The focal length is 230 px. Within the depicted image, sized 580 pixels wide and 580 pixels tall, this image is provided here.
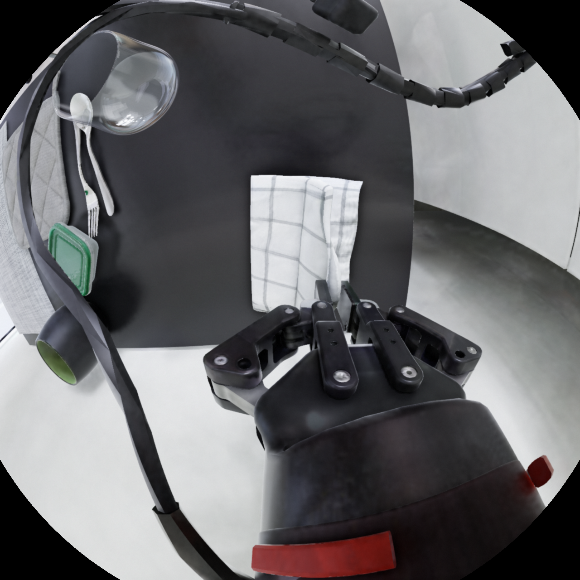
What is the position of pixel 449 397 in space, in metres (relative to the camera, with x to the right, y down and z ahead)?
(0.059, 0.040, 0.065)

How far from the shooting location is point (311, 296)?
0.660ft

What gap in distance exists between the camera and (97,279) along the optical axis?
24.9cm

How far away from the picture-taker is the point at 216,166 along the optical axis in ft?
0.636

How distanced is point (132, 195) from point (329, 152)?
214mm

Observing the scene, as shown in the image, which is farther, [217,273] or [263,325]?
[217,273]

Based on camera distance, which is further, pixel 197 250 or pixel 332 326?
pixel 197 250

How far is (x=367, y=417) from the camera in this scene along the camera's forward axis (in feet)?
0.135

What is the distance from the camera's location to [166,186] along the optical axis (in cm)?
20.0

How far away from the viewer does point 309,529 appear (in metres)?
0.024

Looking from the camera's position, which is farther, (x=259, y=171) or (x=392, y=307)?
(x=259, y=171)

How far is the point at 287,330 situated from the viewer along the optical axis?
0.391 ft

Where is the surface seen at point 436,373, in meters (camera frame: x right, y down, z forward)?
(0.060, 0.034, 0.078)

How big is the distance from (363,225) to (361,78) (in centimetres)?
15.7

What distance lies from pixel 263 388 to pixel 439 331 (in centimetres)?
8.9

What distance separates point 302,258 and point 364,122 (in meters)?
0.148

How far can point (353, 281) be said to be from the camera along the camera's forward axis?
0.257 m
